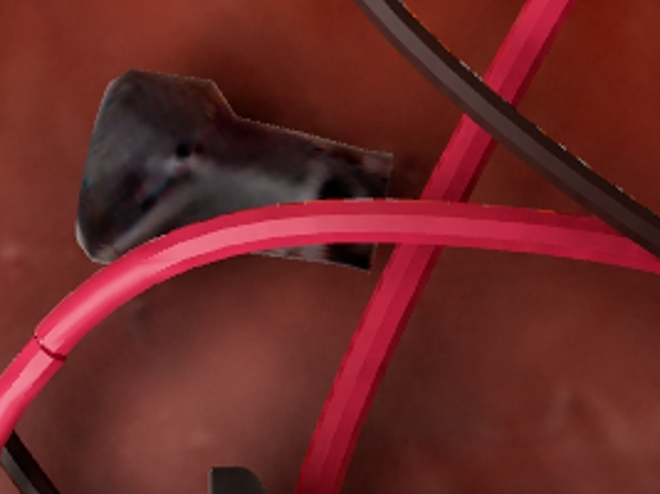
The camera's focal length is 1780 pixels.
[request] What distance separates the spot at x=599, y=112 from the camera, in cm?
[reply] about 15.6 cm
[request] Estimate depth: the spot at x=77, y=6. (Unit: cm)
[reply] about 16.1 cm
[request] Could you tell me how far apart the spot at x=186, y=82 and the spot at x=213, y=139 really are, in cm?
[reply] about 0.6 cm
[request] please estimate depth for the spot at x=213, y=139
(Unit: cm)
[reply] about 14.2 cm
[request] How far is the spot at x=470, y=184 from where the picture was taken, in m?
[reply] about 0.130 m
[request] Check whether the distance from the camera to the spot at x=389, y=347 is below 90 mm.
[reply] no
